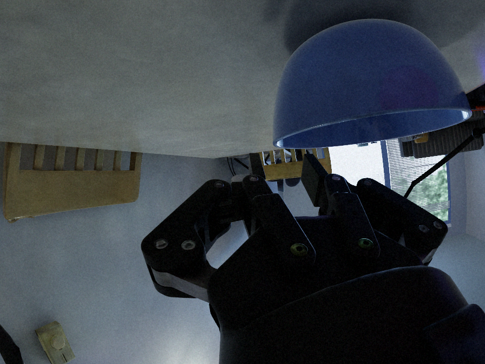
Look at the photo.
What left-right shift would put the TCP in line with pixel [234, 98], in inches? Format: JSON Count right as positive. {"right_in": -1.4}
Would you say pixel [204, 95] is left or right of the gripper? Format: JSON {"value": "left"}
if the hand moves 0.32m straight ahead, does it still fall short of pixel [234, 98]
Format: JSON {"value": false}
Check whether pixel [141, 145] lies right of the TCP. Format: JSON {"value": false}
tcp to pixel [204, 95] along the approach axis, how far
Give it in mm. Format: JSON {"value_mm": 108}
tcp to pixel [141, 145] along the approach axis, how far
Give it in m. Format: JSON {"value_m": 0.334}
